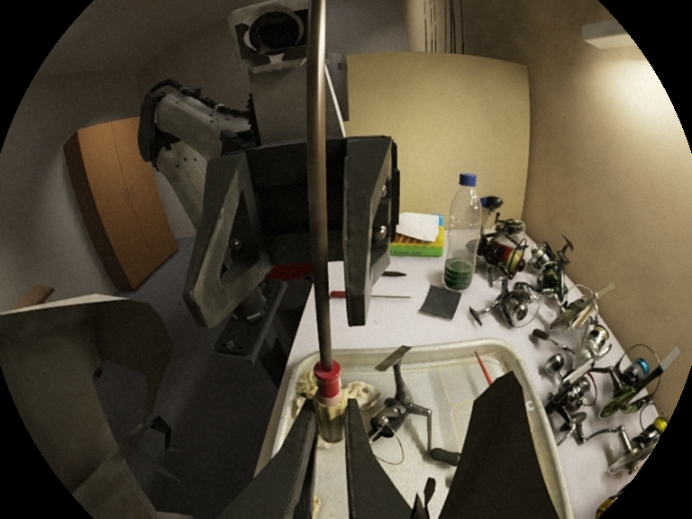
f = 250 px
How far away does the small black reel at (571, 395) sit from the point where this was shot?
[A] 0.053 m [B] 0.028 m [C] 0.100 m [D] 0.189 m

D

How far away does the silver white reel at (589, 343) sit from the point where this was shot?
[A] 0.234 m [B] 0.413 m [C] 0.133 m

A

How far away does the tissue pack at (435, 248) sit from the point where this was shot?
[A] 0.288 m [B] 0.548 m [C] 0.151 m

B

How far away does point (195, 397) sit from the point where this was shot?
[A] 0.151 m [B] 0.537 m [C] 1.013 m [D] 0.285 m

C

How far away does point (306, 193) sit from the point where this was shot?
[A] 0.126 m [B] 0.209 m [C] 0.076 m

A

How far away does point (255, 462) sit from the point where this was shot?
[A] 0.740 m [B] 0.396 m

A

